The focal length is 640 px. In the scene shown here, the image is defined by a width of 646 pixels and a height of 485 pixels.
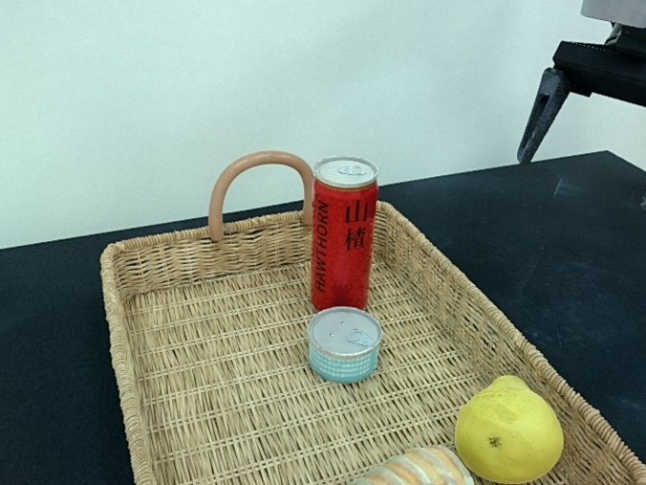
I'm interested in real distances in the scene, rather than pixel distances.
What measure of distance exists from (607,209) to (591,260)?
13.4cm

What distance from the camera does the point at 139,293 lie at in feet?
2.046

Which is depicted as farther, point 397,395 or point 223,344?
point 223,344

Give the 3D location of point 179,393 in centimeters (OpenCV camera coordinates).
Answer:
(-11.2, 11.8, 50.5)

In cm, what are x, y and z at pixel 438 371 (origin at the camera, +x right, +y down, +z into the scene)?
(9.6, 10.8, 53.4)

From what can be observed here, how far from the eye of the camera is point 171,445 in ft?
1.512

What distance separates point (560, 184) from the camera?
858 millimetres

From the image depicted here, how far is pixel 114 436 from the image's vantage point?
476 millimetres

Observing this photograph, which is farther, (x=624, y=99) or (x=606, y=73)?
(x=624, y=99)

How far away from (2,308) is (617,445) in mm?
524

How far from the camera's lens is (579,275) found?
674mm

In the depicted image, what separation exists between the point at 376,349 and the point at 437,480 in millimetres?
143

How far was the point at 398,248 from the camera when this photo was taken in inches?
25.49

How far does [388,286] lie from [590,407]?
0.253 meters

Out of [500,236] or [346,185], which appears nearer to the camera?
[346,185]

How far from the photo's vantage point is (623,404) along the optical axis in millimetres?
518

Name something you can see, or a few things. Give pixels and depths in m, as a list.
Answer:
- small can (347,346): 0.510 m
- drink can (341,242): 0.535 m
- yellow fruit (506,447): 0.402 m

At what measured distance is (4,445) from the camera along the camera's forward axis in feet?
1.531
